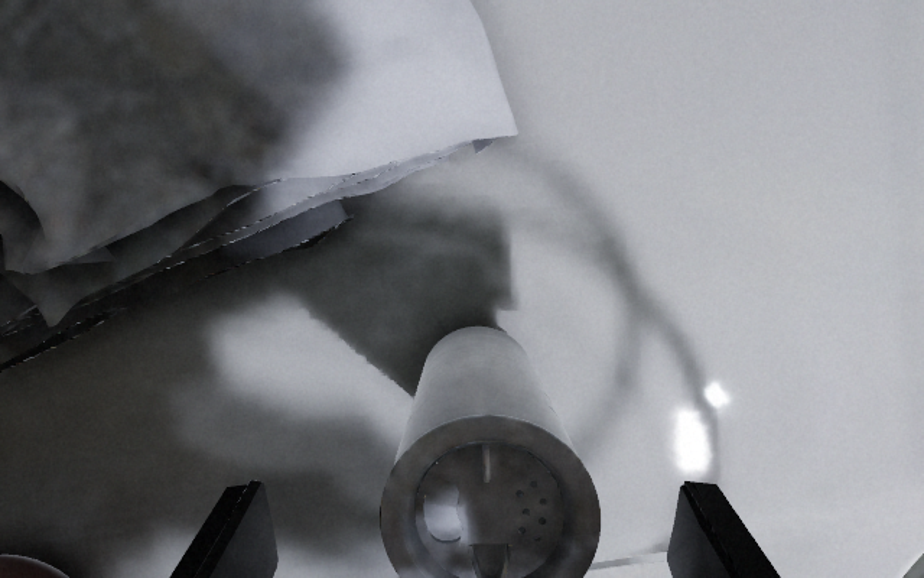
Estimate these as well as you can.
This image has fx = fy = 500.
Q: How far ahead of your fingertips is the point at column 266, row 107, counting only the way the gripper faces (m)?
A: The point at column 266, row 107: 0.05 metres.
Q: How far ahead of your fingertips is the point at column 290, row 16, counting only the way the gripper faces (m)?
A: The point at column 290, row 16: 0.05 metres.
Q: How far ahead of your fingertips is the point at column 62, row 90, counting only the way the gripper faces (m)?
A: The point at column 62, row 90: 0.04 metres.
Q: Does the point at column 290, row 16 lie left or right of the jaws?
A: I'm going with left.
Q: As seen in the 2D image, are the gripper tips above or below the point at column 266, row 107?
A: In the 2D image, the gripper tips are below the point at column 266, row 107.
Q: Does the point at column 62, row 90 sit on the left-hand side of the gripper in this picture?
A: Yes.
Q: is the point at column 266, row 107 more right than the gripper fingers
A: No.
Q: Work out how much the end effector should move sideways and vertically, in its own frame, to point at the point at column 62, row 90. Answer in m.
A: The gripper should go 0.09 metres left and 0.08 metres up.
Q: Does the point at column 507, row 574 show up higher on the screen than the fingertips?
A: No.
